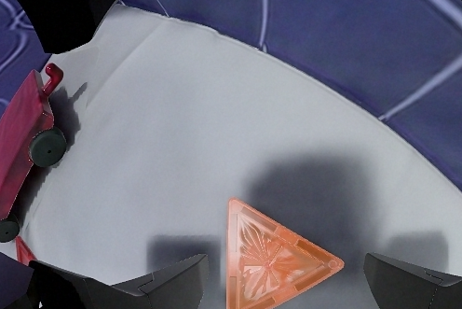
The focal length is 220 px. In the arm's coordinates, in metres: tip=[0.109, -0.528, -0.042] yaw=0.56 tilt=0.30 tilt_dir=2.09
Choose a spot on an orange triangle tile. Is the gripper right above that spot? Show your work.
Orange triangle tile: at (253, 260)
Where the gripper would land: (287, 264)
Error right in the picture ≈ -0.017 m
Error up in the picture ≈ 0.001 m
Picture right, in the arm's axes = (cos(yaw), sin(yaw)) = (cos(0.56), sin(0.56)) = (0.847, 0.531)
Picture up, in the arm's axes = (-sin(yaw), cos(yaw)) = (-0.531, 0.847)
Move = error right × picture right + error up × picture up = -0.017 × (0.847, 0.531) + 0.001 × (-0.531, 0.847) = (-0.015, -0.008) m
Target = tip + move = (0.109, -0.528) + (-0.015, -0.008) = (0.094, -0.536) m
Length of the move = √((-0.015)² + (-0.008)²) = 0.017 m
Lined up (within 0.02 m)? 0.017 < 0.02, so yes
